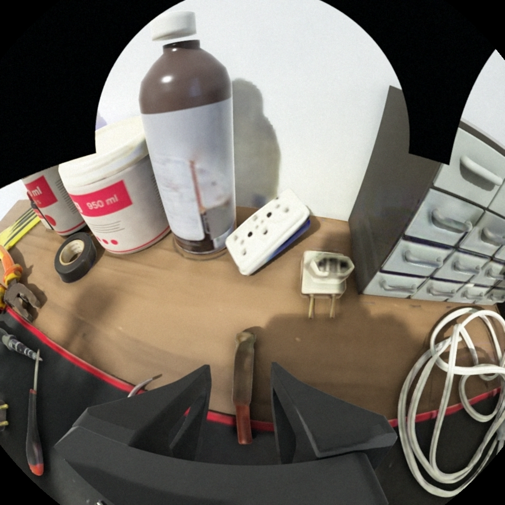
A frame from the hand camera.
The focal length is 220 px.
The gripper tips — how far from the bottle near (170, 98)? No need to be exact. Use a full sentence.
The distance separating the bottle near (170, 98) from the fingertips is 16cm.
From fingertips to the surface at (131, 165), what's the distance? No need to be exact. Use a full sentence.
Measured at the fingertips, my distance to the surface at (131, 165) is 16cm.
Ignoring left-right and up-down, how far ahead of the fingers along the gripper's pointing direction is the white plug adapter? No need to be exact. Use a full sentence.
The fingertips would draw even with the white plug adapter after a forward move of 6cm.
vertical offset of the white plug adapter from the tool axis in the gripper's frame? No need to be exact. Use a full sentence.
Viewed through the wrist-mounted camera, the white plug adapter is displaced vertically from the gripper's boresight by 5cm up.
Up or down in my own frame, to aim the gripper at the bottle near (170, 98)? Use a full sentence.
In the tool frame, the vertical direction toward the bottle near (170, 98) is up.
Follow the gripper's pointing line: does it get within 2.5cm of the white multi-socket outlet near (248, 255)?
No
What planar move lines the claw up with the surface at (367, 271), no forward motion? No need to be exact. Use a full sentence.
The sideways and vertical offset from the gripper's axis to the surface at (367, 271) is 10cm to the right and 4cm up.
